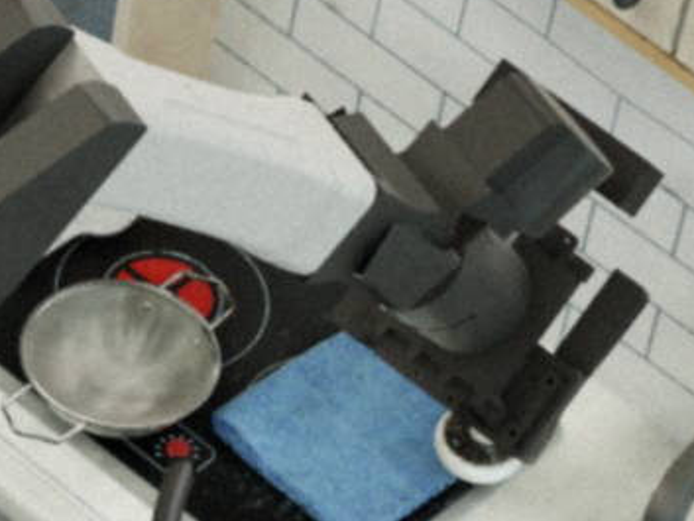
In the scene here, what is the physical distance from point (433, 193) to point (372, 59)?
12.76 inches

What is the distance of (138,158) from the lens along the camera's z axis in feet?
8.138

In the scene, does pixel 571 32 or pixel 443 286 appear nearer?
pixel 443 286

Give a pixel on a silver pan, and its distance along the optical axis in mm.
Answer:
(160,364), 2933 mm

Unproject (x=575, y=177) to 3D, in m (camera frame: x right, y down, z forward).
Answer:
(0.103, -0.037, 2.674)

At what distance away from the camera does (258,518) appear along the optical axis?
9.458 feet

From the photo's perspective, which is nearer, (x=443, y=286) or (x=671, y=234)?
(x=443, y=286)

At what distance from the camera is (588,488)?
115.49 inches

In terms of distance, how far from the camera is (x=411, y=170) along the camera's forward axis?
2.671 meters

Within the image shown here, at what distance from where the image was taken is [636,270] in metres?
2.920

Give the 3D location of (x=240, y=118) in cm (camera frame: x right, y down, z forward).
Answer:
(-4.5, -6.0, 253.5)

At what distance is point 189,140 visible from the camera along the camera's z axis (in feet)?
8.194

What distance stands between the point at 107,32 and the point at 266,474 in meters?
0.431

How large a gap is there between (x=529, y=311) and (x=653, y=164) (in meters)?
0.140

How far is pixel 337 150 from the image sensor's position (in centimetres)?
258.8

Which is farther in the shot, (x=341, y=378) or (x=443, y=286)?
(x=341, y=378)

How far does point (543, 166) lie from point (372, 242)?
0.328 feet

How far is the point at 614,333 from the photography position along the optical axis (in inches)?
109.33
